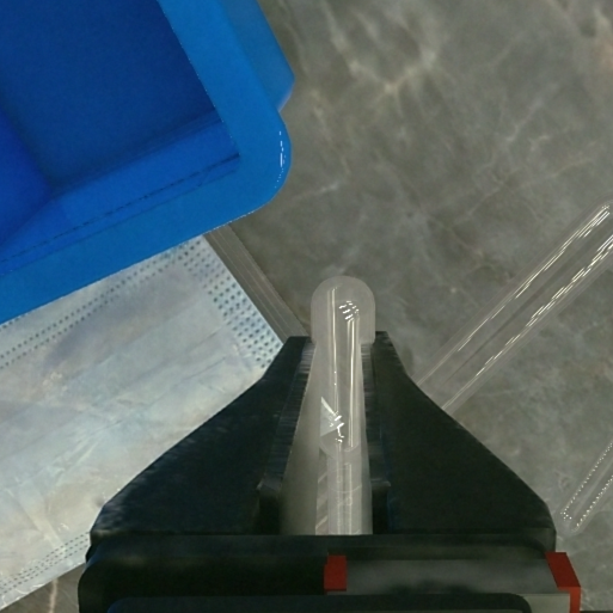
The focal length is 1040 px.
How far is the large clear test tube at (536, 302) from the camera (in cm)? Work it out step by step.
Real size ≈ 1.7 cm
Endpoints: (513, 278), (552, 319)
Size in the image = √((552 - 513)² + (319 - 278)²) = 57 px
Distance = focal length × real size / size in the image = 1040 × 1.7 / 57 = 31.0 cm
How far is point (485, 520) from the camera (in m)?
0.135
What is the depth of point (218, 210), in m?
0.237
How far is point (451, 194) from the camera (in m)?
0.326
